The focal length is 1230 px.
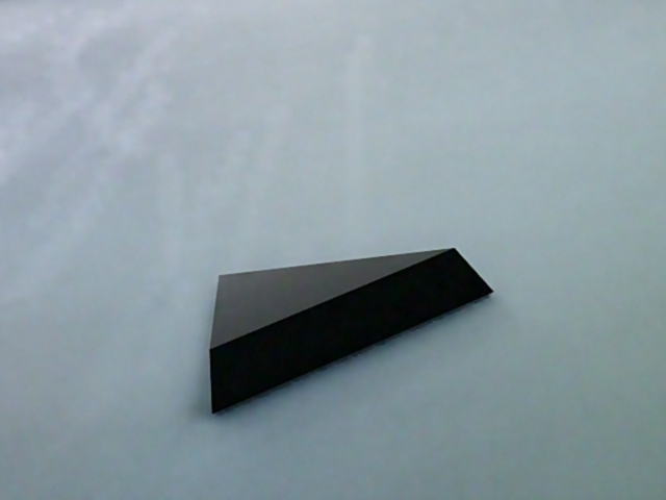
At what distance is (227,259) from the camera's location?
339 millimetres

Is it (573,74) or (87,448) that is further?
(573,74)

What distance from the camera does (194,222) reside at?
1.284ft

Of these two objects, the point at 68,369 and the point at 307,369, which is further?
the point at 68,369

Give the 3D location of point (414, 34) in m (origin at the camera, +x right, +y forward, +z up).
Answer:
(0.052, 0.774, 0.136)

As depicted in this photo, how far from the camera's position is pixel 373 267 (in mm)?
262

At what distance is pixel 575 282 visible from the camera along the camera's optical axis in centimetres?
26.3

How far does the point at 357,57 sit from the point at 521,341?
50.0cm

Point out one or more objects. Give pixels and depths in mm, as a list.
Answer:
- small black wedge (254, 329): 231 mm

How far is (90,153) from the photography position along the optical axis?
57.1 centimetres

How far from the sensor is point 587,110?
437 mm

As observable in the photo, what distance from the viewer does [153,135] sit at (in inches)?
23.02

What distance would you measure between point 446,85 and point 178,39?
1.999 ft

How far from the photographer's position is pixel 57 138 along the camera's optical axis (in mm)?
644

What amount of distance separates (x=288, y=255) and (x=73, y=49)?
3.243ft

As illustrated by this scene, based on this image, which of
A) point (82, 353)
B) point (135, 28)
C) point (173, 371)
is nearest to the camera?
point (173, 371)

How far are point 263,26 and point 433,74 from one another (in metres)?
0.494

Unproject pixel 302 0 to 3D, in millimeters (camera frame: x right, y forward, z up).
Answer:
(-32, 1284, 261)
